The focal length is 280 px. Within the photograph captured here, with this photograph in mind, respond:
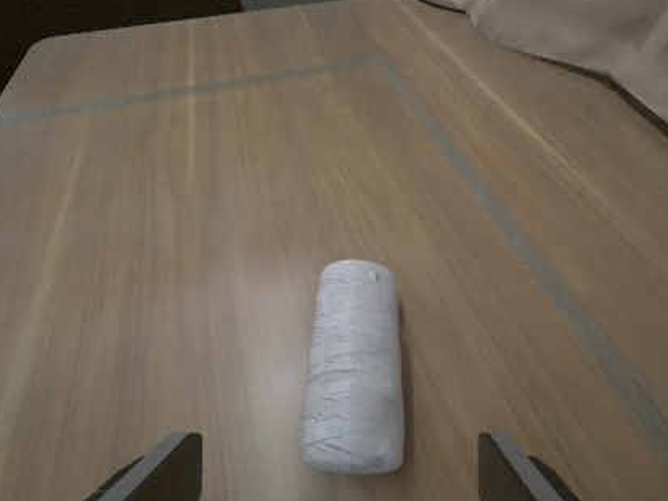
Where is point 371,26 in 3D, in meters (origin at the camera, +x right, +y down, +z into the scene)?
(0.061, -0.348, 0.428)

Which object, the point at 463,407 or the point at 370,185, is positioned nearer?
the point at 463,407

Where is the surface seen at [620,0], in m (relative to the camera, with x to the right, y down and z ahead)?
(0.305, -0.266, 0.265)

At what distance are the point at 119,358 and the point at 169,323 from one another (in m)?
0.03

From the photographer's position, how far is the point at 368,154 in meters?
0.28

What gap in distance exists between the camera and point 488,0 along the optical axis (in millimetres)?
367

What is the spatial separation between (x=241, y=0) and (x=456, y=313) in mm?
1851

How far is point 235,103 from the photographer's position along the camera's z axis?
0.34 metres

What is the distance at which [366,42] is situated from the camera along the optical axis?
40.2cm

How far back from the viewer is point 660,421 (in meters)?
0.14

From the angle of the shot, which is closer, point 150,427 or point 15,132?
point 150,427

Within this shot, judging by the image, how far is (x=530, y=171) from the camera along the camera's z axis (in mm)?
249

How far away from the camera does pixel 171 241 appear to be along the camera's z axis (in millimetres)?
243

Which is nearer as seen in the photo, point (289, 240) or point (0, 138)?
point (289, 240)

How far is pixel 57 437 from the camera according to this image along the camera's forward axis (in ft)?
0.58

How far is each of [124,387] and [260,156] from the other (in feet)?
0.69

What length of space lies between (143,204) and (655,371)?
0.40m
